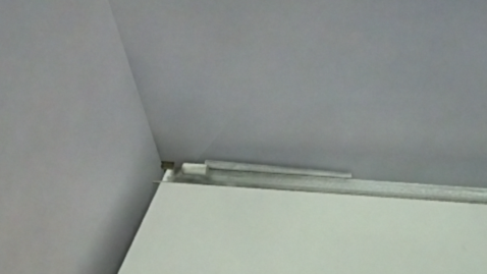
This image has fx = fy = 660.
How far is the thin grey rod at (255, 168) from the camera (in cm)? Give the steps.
Actual size ≈ 15.3 cm
Opposite edges: (182, 167), (323, 170)
Apparent size = √((323 - 182)² + (170 - 167)²) = 141 px
Distance from the camera = focal length × actual size / apparent size = 660 × 15.3 / 141 = 71.6 cm
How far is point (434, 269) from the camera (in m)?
0.57
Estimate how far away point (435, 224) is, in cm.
60.8
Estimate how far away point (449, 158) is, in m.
0.64
